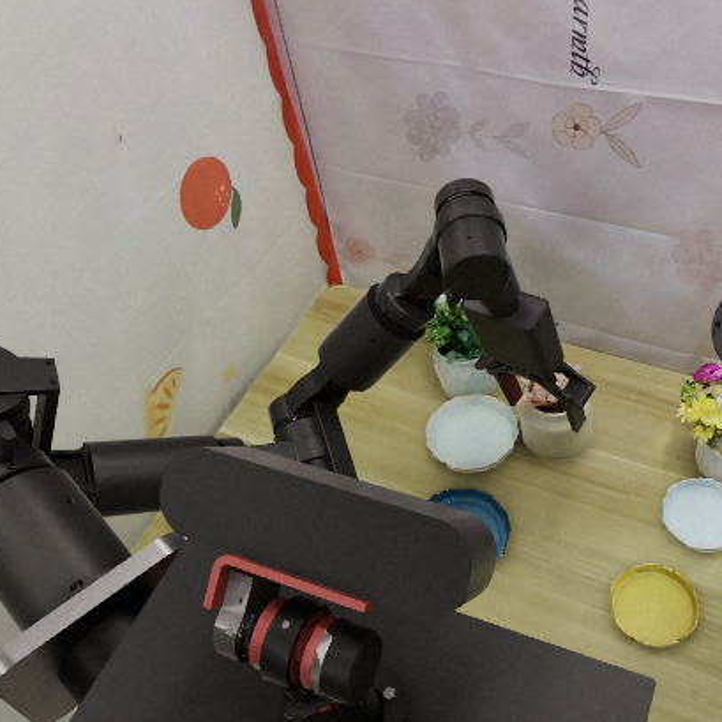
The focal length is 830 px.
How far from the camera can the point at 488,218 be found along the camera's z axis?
2.383 feet

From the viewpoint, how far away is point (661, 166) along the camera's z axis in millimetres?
1020

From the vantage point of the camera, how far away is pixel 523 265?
1259 mm

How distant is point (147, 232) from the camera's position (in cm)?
108.1

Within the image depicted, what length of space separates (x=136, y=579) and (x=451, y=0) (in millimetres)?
758

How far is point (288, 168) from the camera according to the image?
131.0 centimetres

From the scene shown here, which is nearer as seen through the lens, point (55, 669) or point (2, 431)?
point (55, 669)

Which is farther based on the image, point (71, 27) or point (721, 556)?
point (721, 556)

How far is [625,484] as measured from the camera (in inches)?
44.31

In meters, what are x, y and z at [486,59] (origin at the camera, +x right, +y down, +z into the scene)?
(0.157, -0.374, 1.030)

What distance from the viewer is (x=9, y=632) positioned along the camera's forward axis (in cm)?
108.5

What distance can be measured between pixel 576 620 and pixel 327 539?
75.7 centimetres

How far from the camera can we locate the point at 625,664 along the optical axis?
0.96 meters

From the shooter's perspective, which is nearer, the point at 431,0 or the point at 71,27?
the point at 71,27

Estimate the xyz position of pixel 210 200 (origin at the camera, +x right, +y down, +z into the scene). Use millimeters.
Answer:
(-203, -219, 1167)

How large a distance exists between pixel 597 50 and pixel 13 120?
63.5 cm

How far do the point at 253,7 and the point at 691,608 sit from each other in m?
0.97

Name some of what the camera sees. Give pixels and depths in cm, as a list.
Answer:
- small white saucer (706,525): 105.8 cm
- white faceted saucer (456,433): 123.6 cm
- yellow saucer (641,592): 101.7 cm
